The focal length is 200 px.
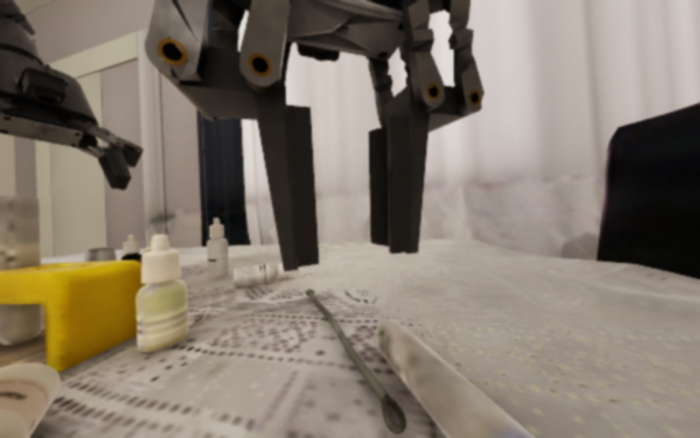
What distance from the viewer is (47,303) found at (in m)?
0.109

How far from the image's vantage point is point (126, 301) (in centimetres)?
13.4

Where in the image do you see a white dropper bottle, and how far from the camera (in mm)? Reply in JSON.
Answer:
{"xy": [242, 278], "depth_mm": 232}

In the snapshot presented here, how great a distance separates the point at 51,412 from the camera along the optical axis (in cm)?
8.1

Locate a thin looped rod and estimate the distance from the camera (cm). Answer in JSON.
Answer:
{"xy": [395, 429], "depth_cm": 6.4}

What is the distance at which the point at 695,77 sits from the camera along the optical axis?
0.592 m

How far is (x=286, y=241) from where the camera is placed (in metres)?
0.068

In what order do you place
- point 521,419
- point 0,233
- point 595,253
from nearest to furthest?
point 521,419 → point 0,233 → point 595,253

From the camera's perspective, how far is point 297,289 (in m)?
0.218

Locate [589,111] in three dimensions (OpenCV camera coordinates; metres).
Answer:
(0.758, -0.339, 0.640)

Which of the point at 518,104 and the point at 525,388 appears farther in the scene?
the point at 518,104

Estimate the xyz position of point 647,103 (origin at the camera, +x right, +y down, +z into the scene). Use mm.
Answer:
(904, -351, 616)

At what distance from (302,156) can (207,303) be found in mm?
200

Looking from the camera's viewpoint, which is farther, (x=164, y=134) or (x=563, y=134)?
(x=164, y=134)

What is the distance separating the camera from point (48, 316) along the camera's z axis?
108mm

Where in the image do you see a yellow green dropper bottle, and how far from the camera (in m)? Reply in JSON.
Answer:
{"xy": [168, 322], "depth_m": 0.121}

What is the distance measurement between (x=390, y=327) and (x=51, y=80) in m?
0.426

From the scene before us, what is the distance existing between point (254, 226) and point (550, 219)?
1.133m

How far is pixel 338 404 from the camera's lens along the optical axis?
7.8cm

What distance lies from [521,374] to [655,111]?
108.6 cm
